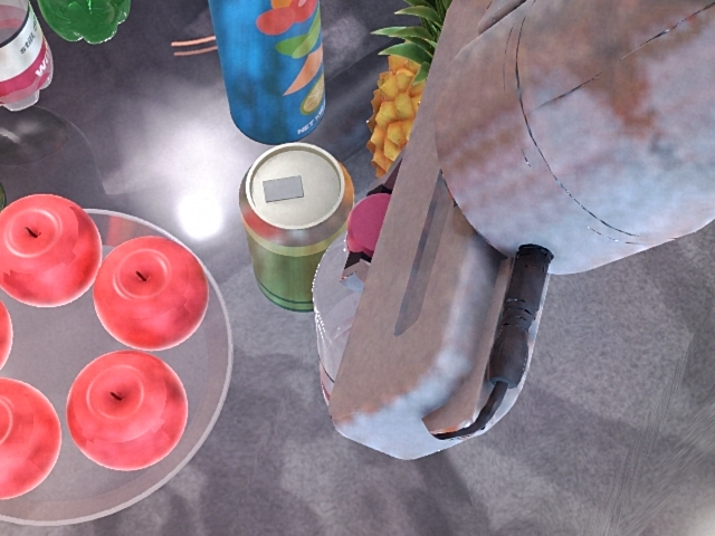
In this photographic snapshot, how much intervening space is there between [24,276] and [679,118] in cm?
48.2

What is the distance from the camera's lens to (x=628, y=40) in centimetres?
28.5

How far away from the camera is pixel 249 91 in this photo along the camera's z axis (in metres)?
0.726

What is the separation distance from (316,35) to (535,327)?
0.385 meters

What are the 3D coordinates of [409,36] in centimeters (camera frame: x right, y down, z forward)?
(2.8, -12.6, 61.2)

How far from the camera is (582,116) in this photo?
30.9 cm

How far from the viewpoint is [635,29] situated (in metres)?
0.283

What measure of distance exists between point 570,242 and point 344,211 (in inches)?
12.06

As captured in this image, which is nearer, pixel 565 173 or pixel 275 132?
pixel 565 173

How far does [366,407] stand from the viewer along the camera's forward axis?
1.228 feet

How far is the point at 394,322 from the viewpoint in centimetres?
38.3

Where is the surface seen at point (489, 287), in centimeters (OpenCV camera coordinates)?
(4.3, 0.6, 36.2)

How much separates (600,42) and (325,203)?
351 millimetres

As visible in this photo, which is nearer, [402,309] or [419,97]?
[402,309]

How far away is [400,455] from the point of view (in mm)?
400

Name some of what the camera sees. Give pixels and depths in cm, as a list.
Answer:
- red apple (105, 398): 63.5 cm

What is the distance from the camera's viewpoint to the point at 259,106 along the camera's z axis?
74.0cm

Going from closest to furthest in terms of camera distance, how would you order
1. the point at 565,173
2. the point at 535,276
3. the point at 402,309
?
the point at 565,173, the point at 535,276, the point at 402,309
